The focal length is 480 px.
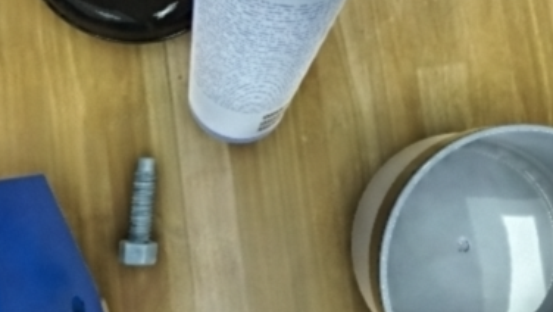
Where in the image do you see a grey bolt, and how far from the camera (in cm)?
[146, 255], 23.8 cm

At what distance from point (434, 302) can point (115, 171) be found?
0.180 meters

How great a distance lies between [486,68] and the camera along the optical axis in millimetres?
271

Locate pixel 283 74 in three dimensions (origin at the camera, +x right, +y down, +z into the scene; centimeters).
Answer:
(0.2, -3.0, 17.1)

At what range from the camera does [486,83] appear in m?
0.271

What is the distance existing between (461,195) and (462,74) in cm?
6.5

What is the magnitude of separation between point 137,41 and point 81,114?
4.9cm

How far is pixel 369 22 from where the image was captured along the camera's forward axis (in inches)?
10.38

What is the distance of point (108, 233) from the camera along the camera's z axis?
9.92 inches

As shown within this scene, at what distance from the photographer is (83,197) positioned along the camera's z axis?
250mm

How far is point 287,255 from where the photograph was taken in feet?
0.860

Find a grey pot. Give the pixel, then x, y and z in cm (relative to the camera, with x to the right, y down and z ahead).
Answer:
[453, 236], at (9.2, 4.1, 26.8)

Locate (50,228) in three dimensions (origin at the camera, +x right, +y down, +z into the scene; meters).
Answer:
(-0.098, 0.031, 0.206)

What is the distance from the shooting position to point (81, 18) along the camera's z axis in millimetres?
236

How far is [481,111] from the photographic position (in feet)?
0.890
